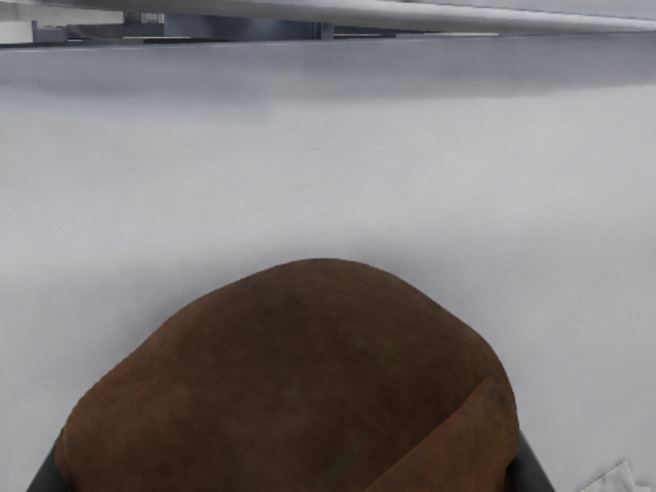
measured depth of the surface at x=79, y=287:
0.201m
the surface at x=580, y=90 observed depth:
0.197m
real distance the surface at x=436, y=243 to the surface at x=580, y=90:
0.042m
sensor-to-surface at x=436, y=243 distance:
0.202m
